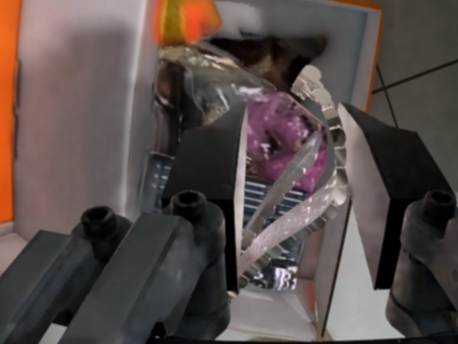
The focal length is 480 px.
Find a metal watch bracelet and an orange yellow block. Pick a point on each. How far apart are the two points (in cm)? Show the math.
Metal watch bracelet: pixel (329, 201), depth ≈ 12.7 cm
Orange yellow block: pixel (193, 4), depth ≈ 36.7 cm
Offset in the image plane ≈ 15.7 cm
Depth offset = 36.7 - 12.7 = 24.0 cm
Straight-line distance = sqrt(offset in the image plane^2 + depth offset^2) = sqrt(15.7^2 + 24.0^2) = 28.7 cm
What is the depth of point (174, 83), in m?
0.384
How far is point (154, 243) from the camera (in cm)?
5.3
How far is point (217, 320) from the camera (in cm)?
7.5
